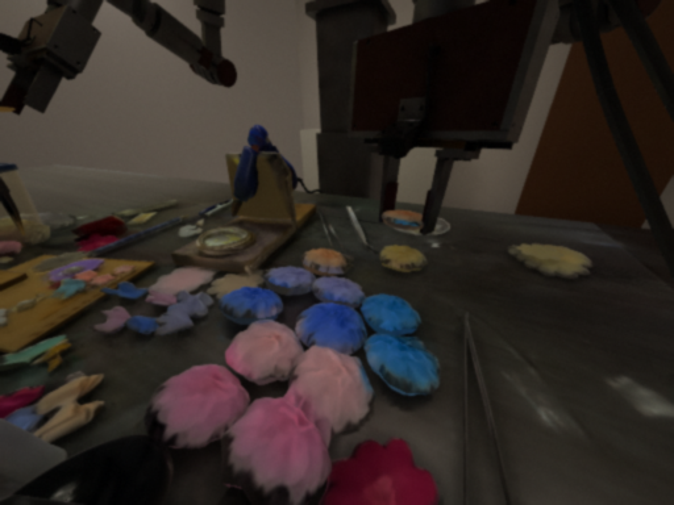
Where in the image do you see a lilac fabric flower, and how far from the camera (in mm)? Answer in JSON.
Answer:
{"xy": [298, 280], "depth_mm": 221}

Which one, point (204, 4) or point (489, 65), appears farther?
point (204, 4)

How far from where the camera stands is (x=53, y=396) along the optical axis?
0.459 feet

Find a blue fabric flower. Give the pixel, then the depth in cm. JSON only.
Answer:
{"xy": [395, 309], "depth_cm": 18.6}

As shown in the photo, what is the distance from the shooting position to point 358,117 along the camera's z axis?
0.248 metres

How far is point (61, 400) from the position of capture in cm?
13.8

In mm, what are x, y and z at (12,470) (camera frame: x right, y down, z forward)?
(-132, 88, 98)

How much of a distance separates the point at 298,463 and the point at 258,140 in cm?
34.2

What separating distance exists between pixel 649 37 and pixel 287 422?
18.9 centimetres

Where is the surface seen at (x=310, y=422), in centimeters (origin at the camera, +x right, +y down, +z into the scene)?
(-1.3, 8.2, 11.7)

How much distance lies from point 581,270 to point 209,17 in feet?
3.311

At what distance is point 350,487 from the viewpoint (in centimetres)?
10.4

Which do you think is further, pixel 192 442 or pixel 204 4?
pixel 204 4

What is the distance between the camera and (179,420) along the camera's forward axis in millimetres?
114

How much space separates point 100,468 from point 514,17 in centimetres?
32.1

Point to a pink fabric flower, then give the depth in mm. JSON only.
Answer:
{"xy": [256, 354], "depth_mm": 147}

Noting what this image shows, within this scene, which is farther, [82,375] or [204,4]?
[204,4]

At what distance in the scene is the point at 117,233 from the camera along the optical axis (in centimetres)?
35.9

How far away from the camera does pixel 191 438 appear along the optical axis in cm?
11.1

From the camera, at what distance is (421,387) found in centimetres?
13.8
